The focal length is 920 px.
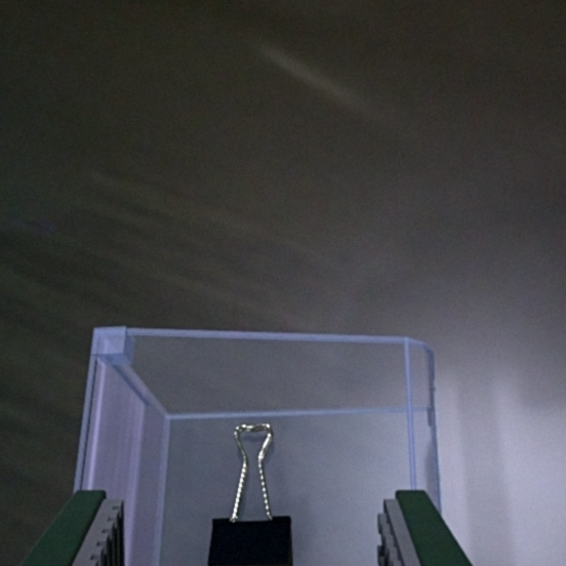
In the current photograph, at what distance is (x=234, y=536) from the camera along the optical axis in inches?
8.67

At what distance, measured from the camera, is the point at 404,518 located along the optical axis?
0.444 ft

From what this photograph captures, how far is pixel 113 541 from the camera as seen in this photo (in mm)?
134

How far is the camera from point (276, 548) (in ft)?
0.709

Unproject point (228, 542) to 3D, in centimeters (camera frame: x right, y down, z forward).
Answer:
(-1.3, 6.3, 21.9)

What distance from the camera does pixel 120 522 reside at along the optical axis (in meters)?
0.141

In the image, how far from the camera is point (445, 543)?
0.411ft

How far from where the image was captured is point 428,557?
12.1cm

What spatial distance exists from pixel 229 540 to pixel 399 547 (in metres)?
0.101

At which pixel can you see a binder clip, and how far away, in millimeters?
(246, 549), 217 millimeters

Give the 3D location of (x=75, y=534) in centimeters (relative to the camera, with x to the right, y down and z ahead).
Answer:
(-2.9, 3.5, 12.8)

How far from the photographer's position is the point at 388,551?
5.13 inches
